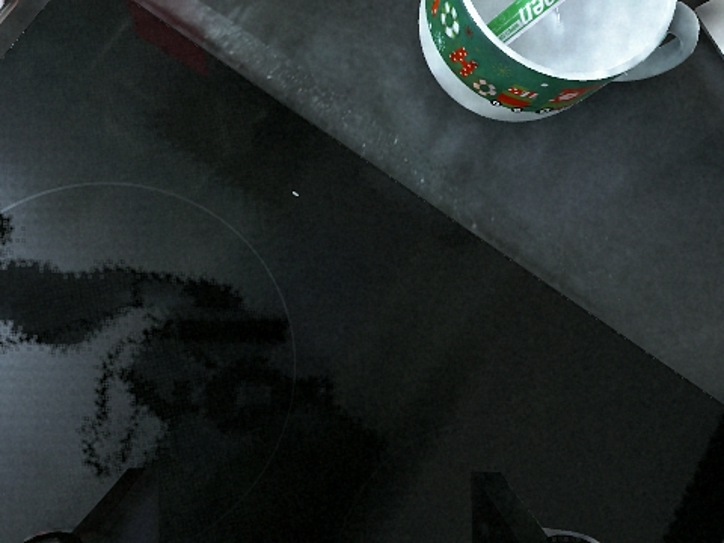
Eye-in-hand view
Input: Out of the spot at [487, 489] and the spot at [112, 254], which is closer in?
Output: The spot at [487, 489].
Input: If I'm looking through this camera, how far away is the spot at [484, 130]?
Output: 36.8 cm.
Input: Estimate the distance from the camera to the spot at [180, 35].
Output: 32.9 cm.
Input: Give the depth of the spot at [125, 208] relative to the camera.
Output: 31.2 cm.
Input: how far is it the spot at [180, 35] to the spot at [703, 540]
Output: 43.7 cm.
Input: What's the depth to the spot at [145, 82]?
Output: 32.2 cm.
Input: how far away is the spot at [145, 82] from the spot at [125, 208]
Output: 7.5 cm.
